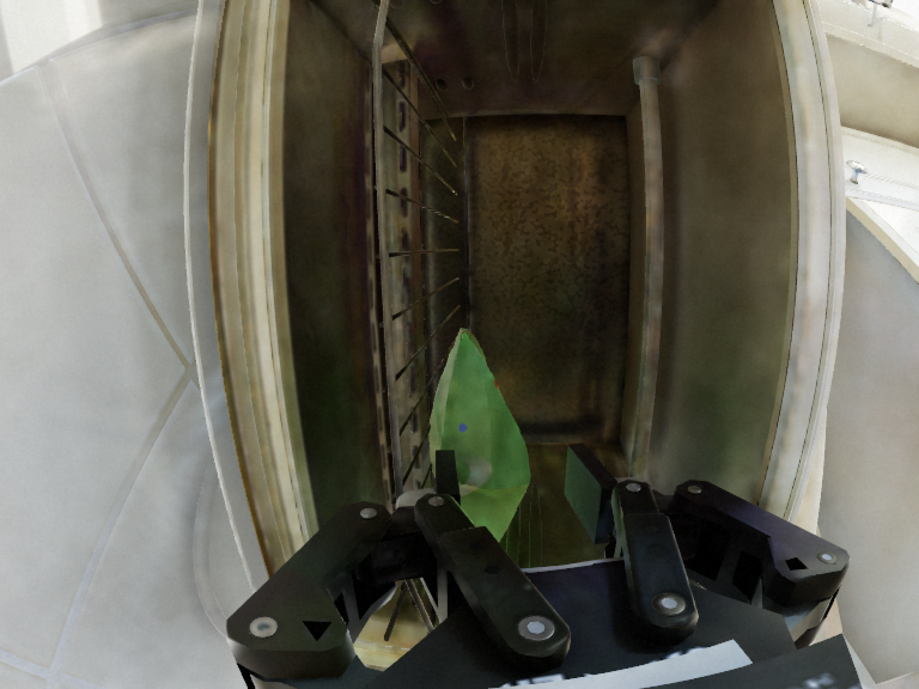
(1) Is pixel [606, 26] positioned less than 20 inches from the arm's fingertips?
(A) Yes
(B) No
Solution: (A) Yes
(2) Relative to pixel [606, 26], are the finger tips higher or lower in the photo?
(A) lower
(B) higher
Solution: (A) lower
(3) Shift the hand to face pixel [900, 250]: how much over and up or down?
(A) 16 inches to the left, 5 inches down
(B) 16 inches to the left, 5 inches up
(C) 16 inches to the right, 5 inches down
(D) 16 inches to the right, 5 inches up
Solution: (D) 16 inches to the right, 5 inches up
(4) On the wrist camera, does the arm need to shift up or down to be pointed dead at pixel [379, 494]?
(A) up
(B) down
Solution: (B) down
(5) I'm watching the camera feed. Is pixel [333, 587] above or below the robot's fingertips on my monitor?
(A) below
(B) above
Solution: (A) below
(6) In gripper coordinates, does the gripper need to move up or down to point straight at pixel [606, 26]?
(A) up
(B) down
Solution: (A) up
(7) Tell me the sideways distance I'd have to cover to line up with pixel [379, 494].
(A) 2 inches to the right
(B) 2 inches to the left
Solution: (B) 2 inches to the left
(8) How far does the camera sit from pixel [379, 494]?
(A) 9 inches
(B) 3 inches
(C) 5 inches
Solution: (A) 9 inches
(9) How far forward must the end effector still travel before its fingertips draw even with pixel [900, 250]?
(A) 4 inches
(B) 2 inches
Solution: (A) 4 inches
